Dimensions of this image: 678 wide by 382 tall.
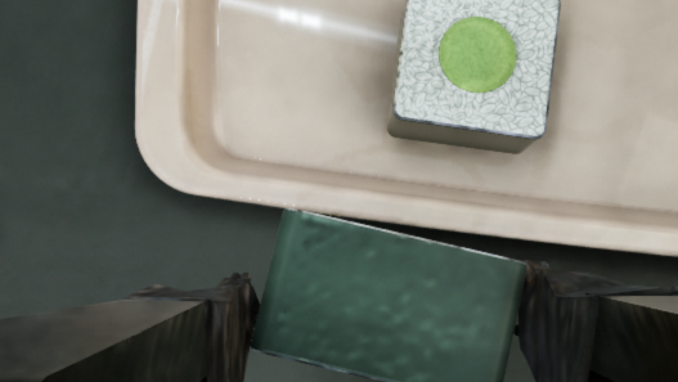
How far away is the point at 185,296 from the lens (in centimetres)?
9.7

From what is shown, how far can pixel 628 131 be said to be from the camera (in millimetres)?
215

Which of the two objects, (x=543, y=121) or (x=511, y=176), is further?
(x=511, y=176)

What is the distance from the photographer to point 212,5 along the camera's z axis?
0.218m

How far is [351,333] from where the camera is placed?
0.375 ft

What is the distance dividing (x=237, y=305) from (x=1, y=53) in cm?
14.5

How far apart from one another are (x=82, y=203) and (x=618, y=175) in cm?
14.3

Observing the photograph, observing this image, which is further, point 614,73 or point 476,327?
point 614,73

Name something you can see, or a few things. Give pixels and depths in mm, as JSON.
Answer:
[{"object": "green block", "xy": [440, 308], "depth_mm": 114}]

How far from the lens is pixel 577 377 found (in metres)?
0.099

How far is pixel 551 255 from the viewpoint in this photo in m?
0.213

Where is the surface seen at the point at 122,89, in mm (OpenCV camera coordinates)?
(-58, -27, 219)

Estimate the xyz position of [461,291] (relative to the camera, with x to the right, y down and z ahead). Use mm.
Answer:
(18, 14, 115)

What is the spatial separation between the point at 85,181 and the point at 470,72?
0.344ft

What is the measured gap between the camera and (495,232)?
201mm

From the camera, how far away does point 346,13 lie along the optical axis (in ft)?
0.718

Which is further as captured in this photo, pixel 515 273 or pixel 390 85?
pixel 390 85
